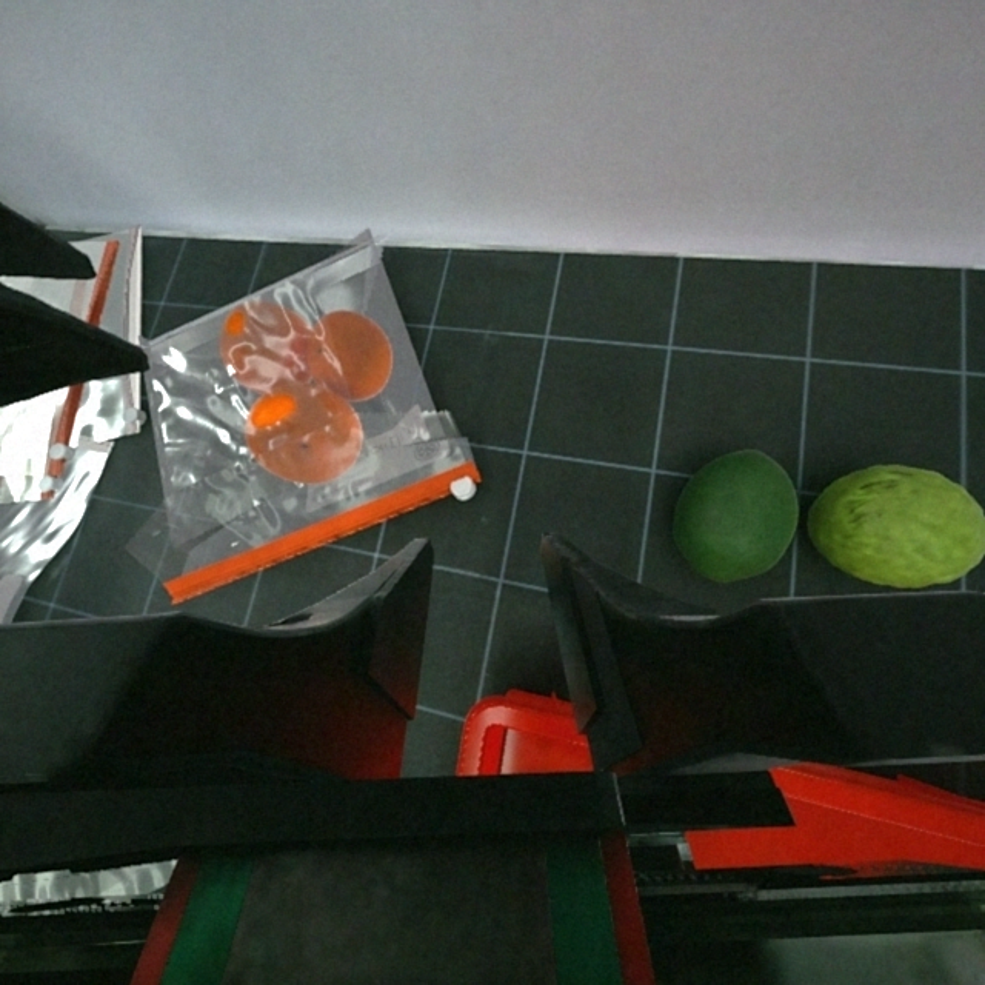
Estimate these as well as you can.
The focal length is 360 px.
TCP approach offset of the orange fruit seen at (274, 411): 139mm
measured fingertip distance to the clear bag seen at (234, 511): 231mm
sideways offset of the light green fruit seen at (907, 531) from fingertips: 233mm right
the dark green fruit seen at (714, 517) lateral position vs fingertips: 141mm right
